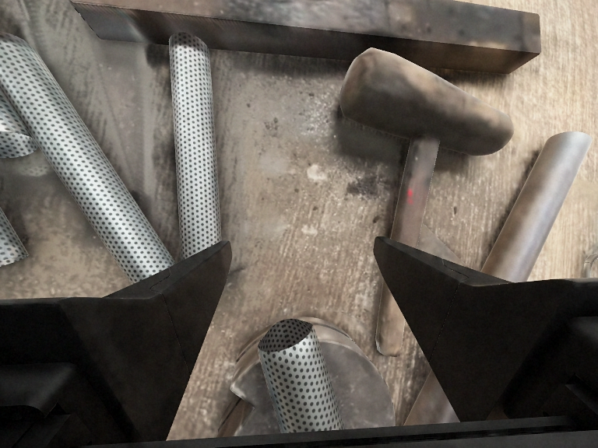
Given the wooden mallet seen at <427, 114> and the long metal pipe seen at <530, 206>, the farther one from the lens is the long metal pipe.
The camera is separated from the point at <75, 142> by 19.3 cm.
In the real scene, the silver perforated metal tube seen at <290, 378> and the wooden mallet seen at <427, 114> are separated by 29.1 cm, point to point.
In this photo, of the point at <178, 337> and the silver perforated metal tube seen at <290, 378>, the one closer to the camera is the point at <178, 337>.
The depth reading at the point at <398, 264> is 9.1 cm.
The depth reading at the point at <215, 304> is 9.0 cm.
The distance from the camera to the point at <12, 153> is 21.1 cm.
